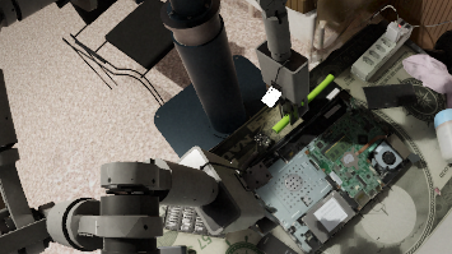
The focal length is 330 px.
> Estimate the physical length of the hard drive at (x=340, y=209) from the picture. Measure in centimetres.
9.9 centimetres
